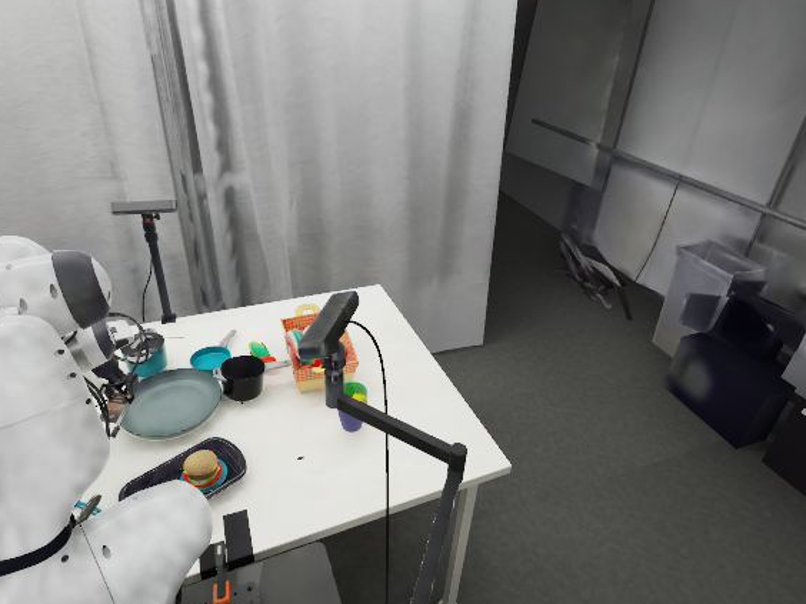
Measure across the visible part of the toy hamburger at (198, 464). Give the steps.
Physical span: about 7.8 cm
Edge pixels: (191, 454), (211, 484)
Apparent span = sqrt((211 - 191)^2 + (484 - 454)^2) = 36 px
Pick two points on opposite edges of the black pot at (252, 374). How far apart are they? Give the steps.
Physical span: about 15.0 cm
Edge pixels: (221, 389), (273, 361)
Apparent span = sqrt((273 - 221)^2 + (389 - 361)^2) = 59 px
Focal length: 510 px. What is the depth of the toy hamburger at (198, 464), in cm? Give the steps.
Distance = focal length * physical span / apparent span = 510 * 7.8 / 36 = 110.5 cm
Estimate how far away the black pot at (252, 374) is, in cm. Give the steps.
Distance = focal length * physical span / apparent span = 510 * 15.0 / 59 = 129.7 cm
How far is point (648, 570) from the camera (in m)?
1.831
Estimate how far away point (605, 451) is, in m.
2.297
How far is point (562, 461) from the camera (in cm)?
223.5
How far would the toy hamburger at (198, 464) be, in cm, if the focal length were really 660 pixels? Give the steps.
Distance = focal length * physical span / apparent span = 660 * 7.8 / 36 = 143.0 cm
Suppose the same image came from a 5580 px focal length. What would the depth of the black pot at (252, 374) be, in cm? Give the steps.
Distance = focal length * physical span / apparent span = 5580 * 15.0 / 59 = 1418.6 cm
